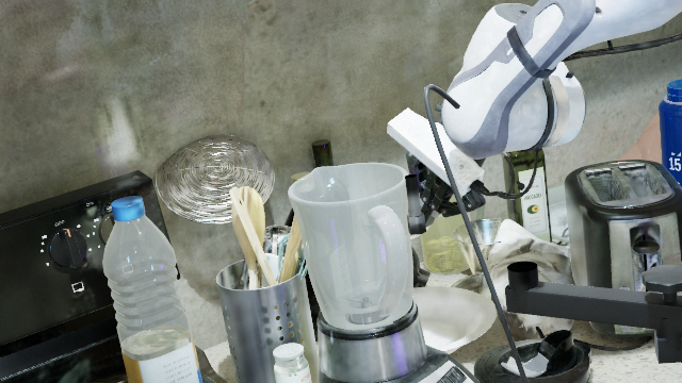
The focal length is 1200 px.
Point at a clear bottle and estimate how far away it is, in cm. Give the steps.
Pixel: (168, 360)
Edge pixels: (114, 300), (179, 286)
Size in pixels = sqrt((179 - 114)^2 + (300 - 286)^2) = 66 px
Physical size ≈ 8.3 cm
Depth = focal length * physical size / size in pixels = 1200 * 8.3 / 66 = 150.9 cm
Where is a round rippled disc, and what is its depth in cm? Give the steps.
Pixel: (159, 179)
Edge pixels: (167, 206), (263, 152)
Size in pixels = sqrt((263 - 167)^2 + (206 - 152)^2) = 110 px
Physical size ≈ 16.6 cm
Depth = focal length * physical size / size in pixels = 1200 * 16.6 / 110 = 181.1 cm
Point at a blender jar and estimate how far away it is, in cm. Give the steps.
Pixel: (344, 243)
Edge pixels: (303, 250), (411, 243)
Size in pixels = sqrt((411 - 303)^2 + (250 - 243)^2) = 108 px
Physical size ≈ 12.9 cm
Depth = focal length * physical size / size in pixels = 1200 * 12.9 / 108 = 143.3 cm
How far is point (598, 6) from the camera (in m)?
1.240
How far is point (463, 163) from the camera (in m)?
1.476
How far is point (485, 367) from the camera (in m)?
1.573
